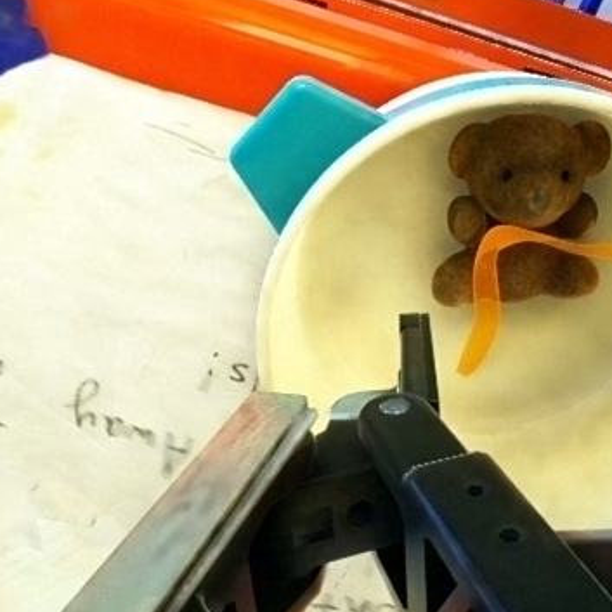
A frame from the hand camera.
Question: whats closer to the camera the surface at (527,472) or the surface at (18,373)
Use a full sentence.
Answer: Out of the surface at (527,472) and the surface at (18,373), closest to the camera is the surface at (527,472).

Question: whats closer to the camera the surface at (293,149) or the surface at (581,312)
Use a full sentence.
Answer: Out of the surface at (293,149) and the surface at (581,312), closest to the camera is the surface at (293,149).

Question: whats closer to the camera the surface at (477,581) or the surface at (66,82)
Use a full sentence.
Answer: Out of the surface at (477,581) and the surface at (66,82), closest to the camera is the surface at (477,581).

